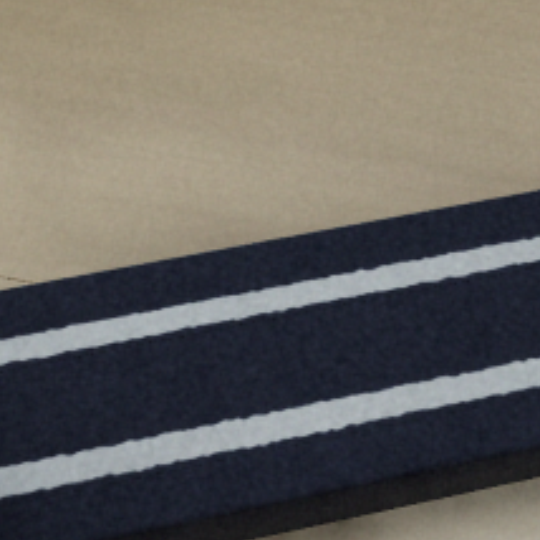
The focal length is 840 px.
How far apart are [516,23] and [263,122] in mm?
76

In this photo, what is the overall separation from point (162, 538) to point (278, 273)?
53mm

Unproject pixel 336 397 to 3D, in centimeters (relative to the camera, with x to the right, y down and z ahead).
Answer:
(1.2, 2.3, 14.7)

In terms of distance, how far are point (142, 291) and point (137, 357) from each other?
1.3cm

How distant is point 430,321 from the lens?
0.506ft

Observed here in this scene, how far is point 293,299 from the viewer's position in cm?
15.5

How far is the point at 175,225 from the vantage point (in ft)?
0.658

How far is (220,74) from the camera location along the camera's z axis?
8.73 inches

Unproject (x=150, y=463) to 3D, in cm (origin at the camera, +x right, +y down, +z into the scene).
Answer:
(-2.1, 3.3, 14.0)

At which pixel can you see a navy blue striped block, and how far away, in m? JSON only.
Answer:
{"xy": [266, 367], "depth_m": 0.149}

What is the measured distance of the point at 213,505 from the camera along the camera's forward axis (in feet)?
0.452

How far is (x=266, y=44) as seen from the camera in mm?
227

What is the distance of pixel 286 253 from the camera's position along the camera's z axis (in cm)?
16.0

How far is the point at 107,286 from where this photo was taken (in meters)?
0.156
